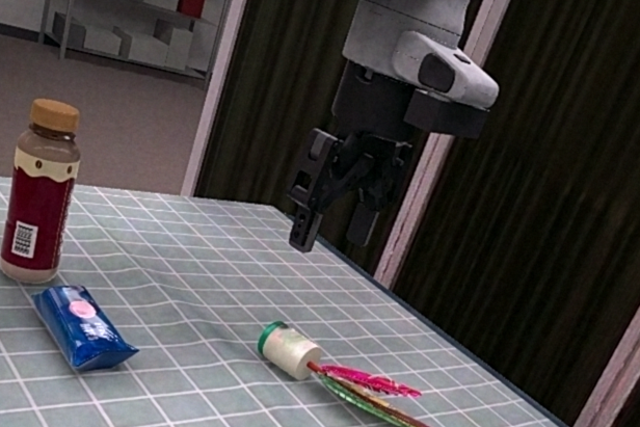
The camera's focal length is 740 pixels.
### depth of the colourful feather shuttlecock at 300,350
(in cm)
70.6 cm

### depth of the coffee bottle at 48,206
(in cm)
68.5 cm

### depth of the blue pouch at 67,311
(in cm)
63.3 cm

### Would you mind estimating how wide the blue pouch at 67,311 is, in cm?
4.8 cm

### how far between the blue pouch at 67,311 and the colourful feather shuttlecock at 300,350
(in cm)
21.3 cm

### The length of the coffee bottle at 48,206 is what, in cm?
14.9 cm

